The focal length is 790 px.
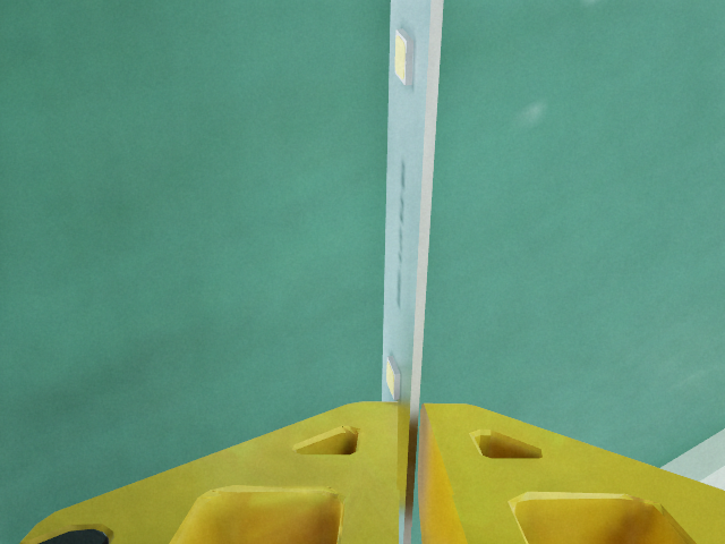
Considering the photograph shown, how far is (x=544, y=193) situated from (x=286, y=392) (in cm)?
5.7

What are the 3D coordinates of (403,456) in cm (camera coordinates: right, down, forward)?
(0.4, 1.9, 8.2)

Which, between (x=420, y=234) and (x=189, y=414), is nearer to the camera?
(x=420, y=234)

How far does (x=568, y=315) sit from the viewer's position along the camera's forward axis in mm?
165

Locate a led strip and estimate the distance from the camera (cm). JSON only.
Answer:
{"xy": [403, 315], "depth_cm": 7.4}

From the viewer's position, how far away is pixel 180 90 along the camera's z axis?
0.10 metres

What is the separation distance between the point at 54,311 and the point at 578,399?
4.85 inches

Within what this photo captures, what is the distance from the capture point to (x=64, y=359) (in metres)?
0.11

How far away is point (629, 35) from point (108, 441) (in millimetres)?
106

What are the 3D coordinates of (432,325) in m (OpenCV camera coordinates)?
(0.013, 0.010, 0.146)

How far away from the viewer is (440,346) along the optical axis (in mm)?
151

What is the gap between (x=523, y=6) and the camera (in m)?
0.12

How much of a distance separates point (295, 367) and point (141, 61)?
0.06 metres

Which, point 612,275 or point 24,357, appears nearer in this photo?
point 24,357

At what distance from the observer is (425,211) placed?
0.06 m

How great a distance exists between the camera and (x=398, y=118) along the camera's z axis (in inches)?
2.62

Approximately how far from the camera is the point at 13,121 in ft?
0.30

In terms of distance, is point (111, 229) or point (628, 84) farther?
point (628, 84)
